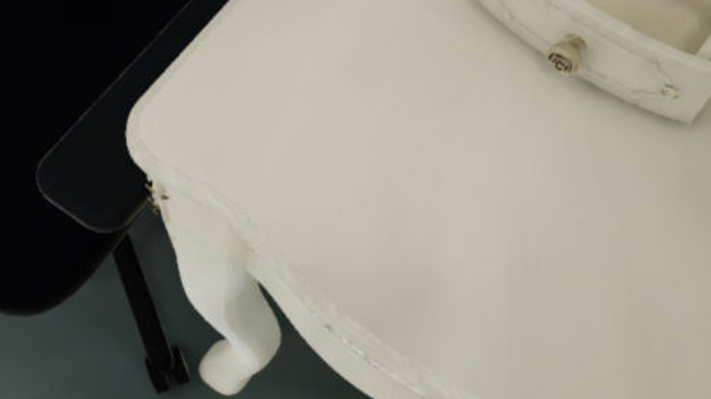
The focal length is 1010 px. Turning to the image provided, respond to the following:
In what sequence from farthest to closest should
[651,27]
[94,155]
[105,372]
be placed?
[105,372] → [94,155] → [651,27]

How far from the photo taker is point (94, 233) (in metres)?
0.985

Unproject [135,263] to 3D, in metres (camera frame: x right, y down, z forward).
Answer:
(-0.288, 0.084, 1.317)

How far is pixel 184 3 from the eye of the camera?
107.7 cm

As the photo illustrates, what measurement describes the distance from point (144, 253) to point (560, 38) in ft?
2.961

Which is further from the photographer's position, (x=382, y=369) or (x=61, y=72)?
(x=61, y=72)

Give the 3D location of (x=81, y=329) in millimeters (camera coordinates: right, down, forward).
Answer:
(-382, 181, 1396)

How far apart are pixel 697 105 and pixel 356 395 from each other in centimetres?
81.5

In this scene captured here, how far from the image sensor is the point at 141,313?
130.4 cm

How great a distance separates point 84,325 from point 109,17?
0.508m

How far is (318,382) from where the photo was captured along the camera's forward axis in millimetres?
1377

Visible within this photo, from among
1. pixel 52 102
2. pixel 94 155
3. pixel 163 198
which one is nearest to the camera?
pixel 163 198

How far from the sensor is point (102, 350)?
1386 mm

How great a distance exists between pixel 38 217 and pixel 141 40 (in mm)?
217

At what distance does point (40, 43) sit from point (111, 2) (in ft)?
0.283

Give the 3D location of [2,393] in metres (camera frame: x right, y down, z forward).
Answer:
(-0.481, 0.265, 1.361)

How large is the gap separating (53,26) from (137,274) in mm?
378

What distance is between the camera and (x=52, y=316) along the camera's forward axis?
140.2 centimetres

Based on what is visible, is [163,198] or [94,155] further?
[94,155]

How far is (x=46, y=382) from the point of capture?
1369 millimetres

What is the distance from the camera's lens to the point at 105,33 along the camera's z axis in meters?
1.062

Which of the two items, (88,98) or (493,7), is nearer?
(493,7)

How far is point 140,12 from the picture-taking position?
3.516 feet
